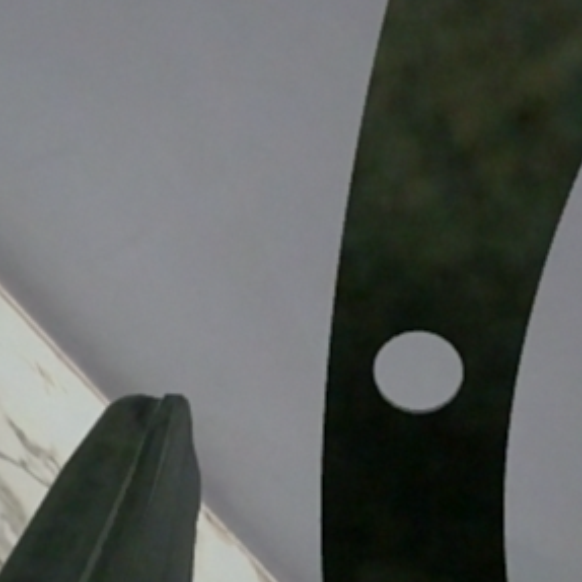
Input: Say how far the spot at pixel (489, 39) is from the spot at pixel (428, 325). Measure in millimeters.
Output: 26 mm
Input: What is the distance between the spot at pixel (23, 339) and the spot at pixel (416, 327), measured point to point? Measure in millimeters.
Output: 455 mm
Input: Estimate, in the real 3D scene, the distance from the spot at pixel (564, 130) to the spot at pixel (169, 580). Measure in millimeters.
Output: 55 mm
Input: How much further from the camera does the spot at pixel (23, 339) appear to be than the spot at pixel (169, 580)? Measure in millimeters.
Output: 433 mm
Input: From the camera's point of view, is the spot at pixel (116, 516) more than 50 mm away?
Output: Yes
